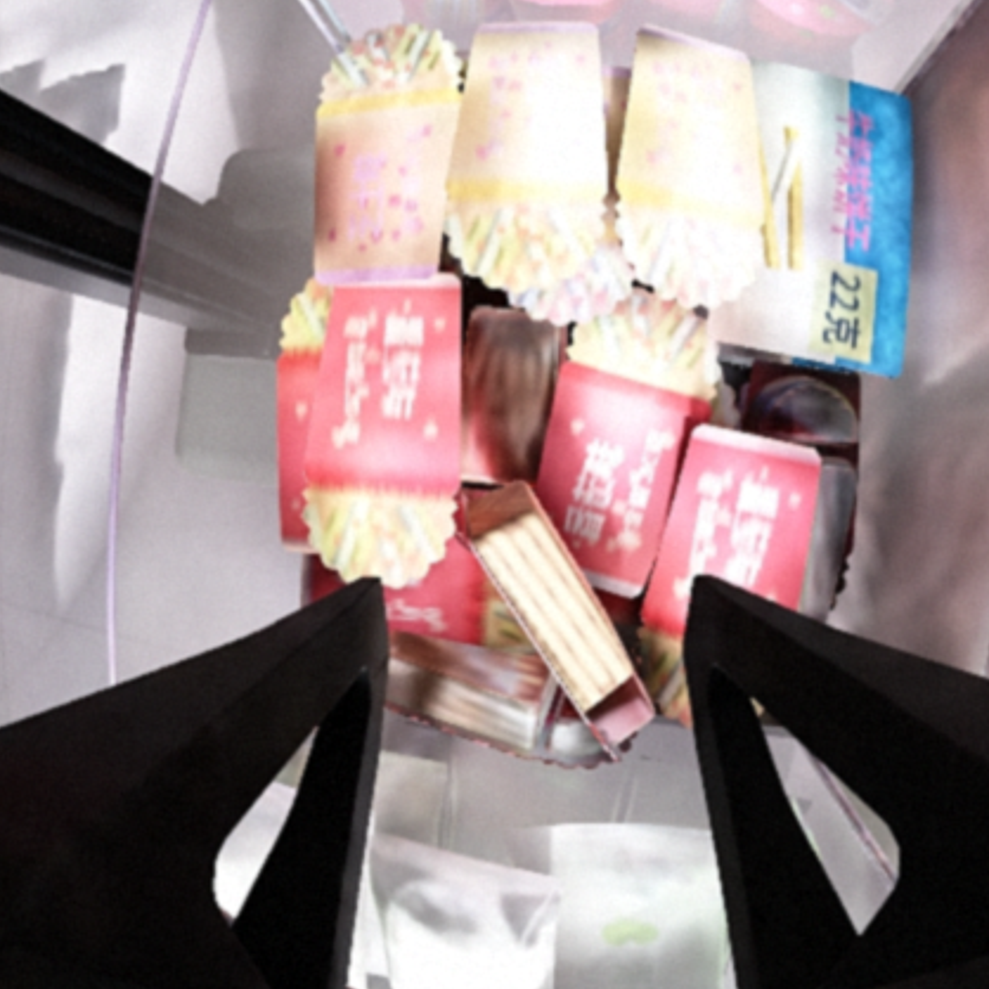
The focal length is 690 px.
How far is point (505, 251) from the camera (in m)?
0.23
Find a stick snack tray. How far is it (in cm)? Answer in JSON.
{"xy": [552, 609], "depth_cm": 21.1}
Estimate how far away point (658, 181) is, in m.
0.22
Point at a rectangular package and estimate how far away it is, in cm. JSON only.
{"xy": [834, 306], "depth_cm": 22.5}
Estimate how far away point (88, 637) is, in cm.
113.1
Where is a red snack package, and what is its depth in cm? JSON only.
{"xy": [396, 389], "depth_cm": 23.5}
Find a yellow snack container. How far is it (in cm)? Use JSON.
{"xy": [375, 216], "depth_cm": 23.1}
